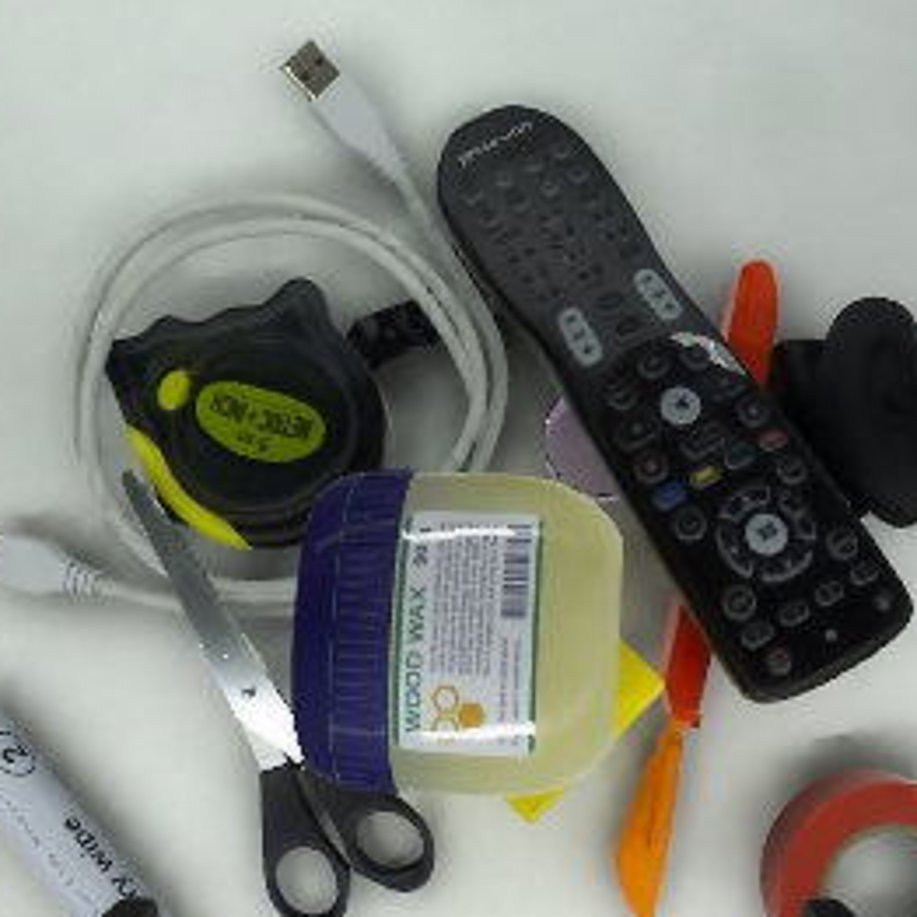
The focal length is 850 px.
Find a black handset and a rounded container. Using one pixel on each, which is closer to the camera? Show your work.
Black handset: pixel (719, 488), depth ≈ 21.9 cm
Rounded container: pixel (498, 645), depth ≈ 16.9 cm
Comparison: 16.9 < 21.9
Closer: rounded container
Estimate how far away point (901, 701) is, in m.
0.264
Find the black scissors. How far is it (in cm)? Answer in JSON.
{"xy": [257, 687], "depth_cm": 24.1}
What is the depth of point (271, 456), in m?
0.232
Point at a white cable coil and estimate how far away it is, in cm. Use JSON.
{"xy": [341, 106], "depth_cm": 25.3}
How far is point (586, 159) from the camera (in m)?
0.251
